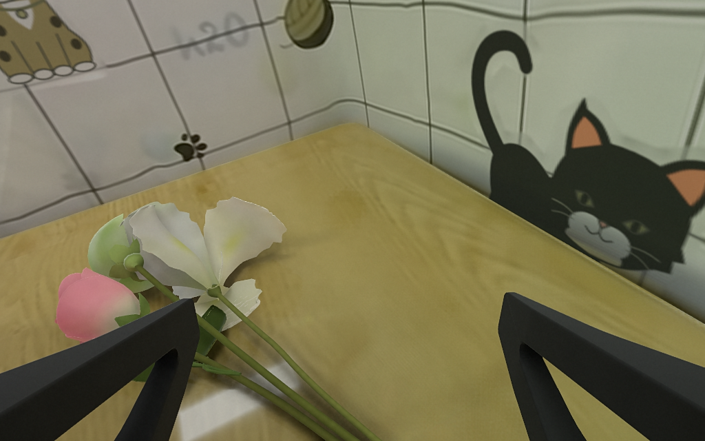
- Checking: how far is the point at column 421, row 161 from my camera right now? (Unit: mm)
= 435
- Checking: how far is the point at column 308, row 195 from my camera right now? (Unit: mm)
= 413
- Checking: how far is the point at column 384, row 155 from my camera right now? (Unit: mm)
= 459
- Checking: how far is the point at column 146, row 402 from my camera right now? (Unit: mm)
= 100
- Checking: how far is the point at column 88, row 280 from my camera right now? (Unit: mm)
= 262
